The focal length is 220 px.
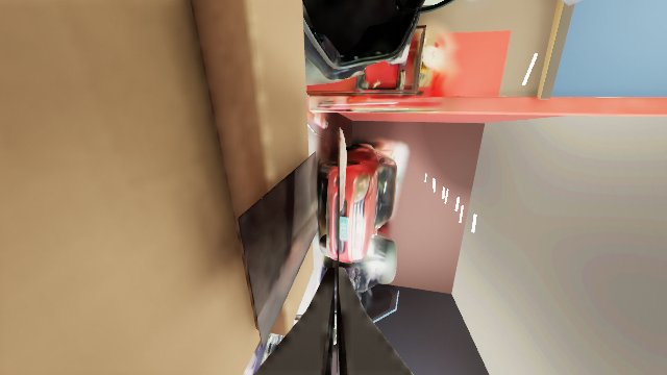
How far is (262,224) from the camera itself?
0.117 meters

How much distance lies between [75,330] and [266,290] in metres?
0.075

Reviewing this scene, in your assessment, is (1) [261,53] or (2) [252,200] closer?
(1) [261,53]

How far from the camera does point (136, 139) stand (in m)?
0.081

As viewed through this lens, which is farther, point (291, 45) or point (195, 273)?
point (291, 45)

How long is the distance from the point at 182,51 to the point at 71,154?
62 mm

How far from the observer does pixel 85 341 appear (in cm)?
7.1

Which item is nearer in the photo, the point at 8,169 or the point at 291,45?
the point at 8,169

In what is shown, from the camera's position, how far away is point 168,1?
9.0 centimetres

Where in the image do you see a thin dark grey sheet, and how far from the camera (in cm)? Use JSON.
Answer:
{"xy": [276, 269], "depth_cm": 14.1}

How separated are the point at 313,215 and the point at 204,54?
0.154m

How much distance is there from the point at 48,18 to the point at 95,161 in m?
0.039

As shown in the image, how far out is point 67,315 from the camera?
6.6 centimetres

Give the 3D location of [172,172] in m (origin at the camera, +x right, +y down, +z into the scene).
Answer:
(-0.072, -0.007, 0.097)

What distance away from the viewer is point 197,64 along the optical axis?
10.6 cm

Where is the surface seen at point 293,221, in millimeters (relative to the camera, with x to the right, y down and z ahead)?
(-31, 26, 165)

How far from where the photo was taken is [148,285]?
0.090m

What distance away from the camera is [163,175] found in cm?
9.3
